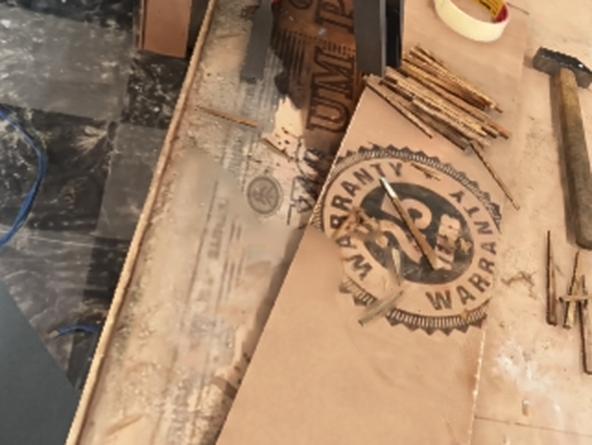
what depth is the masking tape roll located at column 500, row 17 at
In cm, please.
72.8
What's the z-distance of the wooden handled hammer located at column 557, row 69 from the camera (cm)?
71.7
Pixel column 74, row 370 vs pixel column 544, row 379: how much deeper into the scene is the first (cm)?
54.9
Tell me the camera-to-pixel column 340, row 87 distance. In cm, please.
62.0
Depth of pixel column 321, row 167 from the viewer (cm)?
54.9
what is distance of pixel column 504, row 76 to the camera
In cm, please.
67.1
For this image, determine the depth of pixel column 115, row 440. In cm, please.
37.9
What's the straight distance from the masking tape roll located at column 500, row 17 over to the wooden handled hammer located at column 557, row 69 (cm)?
9.3
